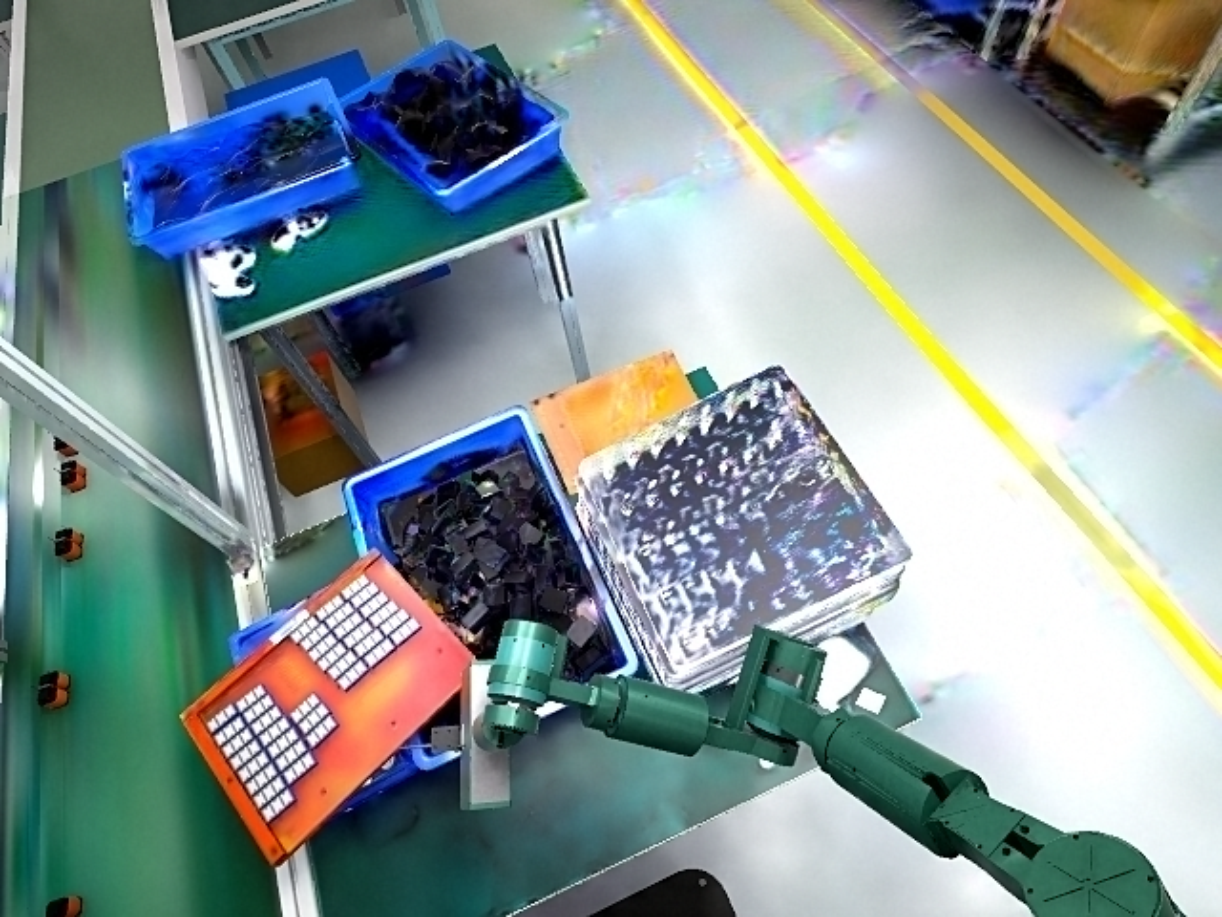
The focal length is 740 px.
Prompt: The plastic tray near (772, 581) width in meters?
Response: about 0.355 metres

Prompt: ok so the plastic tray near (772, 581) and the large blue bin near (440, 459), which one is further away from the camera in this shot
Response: the large blue bin

